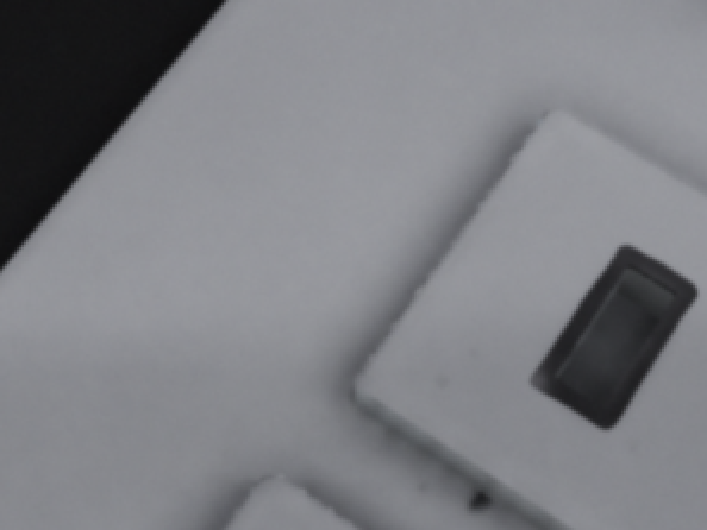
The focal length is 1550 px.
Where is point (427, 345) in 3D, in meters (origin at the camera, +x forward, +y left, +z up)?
(0.204, -0.010, -0.011)

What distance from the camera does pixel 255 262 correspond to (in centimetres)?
21.7

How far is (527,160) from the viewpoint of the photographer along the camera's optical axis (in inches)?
8.43

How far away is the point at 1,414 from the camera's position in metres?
0.208

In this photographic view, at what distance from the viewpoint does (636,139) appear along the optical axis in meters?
0.225

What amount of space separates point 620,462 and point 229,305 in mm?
57

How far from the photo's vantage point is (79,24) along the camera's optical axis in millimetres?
237

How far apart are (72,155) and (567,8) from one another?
7.7 cm

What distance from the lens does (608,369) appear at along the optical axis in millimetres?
214

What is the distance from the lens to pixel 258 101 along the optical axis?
0.226 metres

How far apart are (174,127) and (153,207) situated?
1.3 centimetres

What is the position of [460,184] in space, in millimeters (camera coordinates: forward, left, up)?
(222, -15, 12)

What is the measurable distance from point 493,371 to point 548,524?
21mm

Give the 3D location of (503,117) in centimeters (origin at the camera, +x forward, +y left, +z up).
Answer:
(22.6, -2.2, 2.1)

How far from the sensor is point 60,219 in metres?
0.218

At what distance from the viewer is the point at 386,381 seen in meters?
0.202
